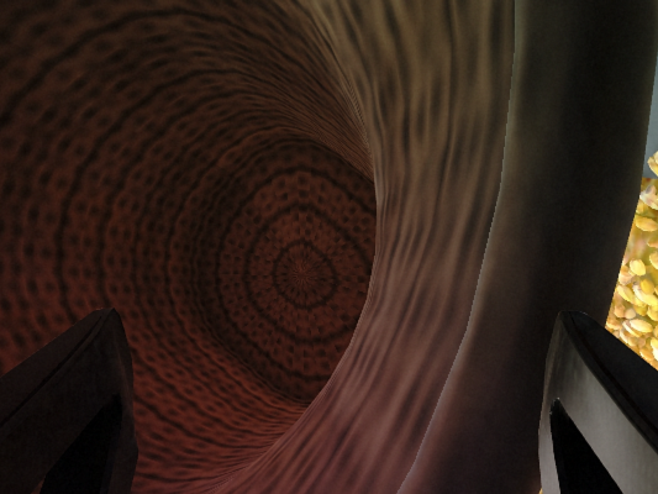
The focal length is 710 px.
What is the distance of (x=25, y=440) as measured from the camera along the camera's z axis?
73 mm

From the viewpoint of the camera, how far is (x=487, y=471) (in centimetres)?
13.3

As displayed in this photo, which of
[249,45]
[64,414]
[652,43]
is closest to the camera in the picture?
[64,414]

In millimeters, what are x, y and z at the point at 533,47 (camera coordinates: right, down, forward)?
(38, -37, 132)

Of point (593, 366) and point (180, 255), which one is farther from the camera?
point (180, 255)

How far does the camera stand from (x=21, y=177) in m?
0.505

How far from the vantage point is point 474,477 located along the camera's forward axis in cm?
13.3

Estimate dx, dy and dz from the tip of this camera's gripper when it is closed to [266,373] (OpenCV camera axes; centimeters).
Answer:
(-5.9, 10.4, 56.6)

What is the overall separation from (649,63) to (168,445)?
450 mm

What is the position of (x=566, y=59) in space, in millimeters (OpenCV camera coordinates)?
(42, -33, 127)

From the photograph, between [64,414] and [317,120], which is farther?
[317,120]

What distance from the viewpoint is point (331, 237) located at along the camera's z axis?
646 mm

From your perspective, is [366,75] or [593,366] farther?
[366,75]

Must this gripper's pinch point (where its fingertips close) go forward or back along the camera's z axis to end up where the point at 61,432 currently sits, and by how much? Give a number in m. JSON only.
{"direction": "back", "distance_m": 0.022}

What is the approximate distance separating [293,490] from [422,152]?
0.121m

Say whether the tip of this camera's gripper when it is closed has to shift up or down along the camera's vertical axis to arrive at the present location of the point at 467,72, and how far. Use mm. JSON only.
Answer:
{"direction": "up", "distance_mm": 61}

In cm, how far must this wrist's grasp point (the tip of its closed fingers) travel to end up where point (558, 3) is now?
7.6

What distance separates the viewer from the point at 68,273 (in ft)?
1.823

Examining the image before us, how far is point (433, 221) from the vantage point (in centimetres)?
20.9

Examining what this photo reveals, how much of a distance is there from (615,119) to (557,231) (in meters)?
0.022

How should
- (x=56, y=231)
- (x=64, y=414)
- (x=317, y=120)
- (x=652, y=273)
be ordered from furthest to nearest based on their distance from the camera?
(x=56, y=231), (x=317, y=120), (x=652, y=273), (x=64, y=414)

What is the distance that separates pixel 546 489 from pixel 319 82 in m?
0.326

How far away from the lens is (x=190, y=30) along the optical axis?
0.445m

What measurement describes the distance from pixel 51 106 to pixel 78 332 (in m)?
0.433

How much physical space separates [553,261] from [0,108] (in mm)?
429

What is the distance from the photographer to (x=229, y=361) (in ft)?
2.156

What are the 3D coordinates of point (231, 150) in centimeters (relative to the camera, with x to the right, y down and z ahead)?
(-8.6, -8.6, 63.3)
